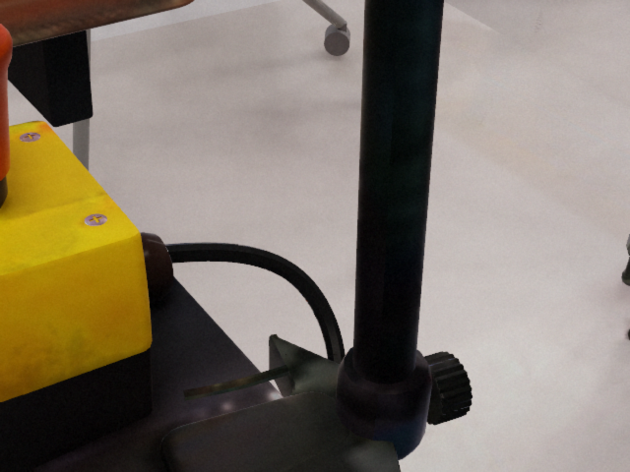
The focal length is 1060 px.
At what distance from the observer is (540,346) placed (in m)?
1.393

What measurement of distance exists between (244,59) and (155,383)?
1812 millimetres

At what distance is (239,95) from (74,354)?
67.29 inches

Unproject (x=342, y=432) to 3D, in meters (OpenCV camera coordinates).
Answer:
(0.007, 0.051, 0.277)

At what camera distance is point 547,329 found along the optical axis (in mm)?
1422

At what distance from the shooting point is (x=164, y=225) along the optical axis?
1.594 m

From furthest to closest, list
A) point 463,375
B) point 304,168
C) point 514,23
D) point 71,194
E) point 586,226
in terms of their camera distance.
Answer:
point 514,23, point 304,168, point 586,226, point 463,375, point 71,194

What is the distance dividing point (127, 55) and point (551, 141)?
82.6 centimetres

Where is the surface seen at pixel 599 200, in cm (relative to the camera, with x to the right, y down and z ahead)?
(45.3, -5.7, 168.7)

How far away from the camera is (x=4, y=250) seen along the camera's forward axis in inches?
9.60

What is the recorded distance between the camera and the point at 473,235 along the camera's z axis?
5.238 feet

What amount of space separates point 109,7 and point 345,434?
8.55 inches

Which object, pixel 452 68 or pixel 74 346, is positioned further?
pixel 452 68

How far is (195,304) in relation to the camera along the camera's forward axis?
1.053 feet

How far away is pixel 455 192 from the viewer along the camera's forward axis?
66.67 inches

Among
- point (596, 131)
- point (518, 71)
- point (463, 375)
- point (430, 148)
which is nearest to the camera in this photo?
point (430, 148)

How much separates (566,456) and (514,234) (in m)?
0.449

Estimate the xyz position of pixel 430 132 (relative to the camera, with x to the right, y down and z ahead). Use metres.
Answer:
(0.025, -0.023, 0.231)

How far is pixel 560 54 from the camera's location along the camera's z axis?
212.0cm

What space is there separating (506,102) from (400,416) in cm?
173.2

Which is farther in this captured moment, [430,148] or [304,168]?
[304,168]

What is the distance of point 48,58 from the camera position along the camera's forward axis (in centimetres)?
45.3
